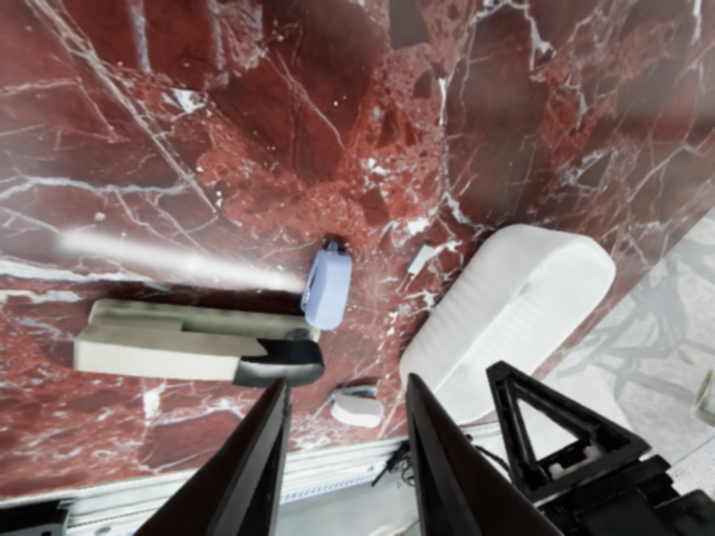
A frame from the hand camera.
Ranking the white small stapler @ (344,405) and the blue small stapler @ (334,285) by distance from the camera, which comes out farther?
My answer is the white small stapler.
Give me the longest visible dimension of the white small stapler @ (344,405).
Probably 2.4 in.
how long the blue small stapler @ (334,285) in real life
Maybe 2.6 in.
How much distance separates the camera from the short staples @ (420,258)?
Roughly 9.1 in.
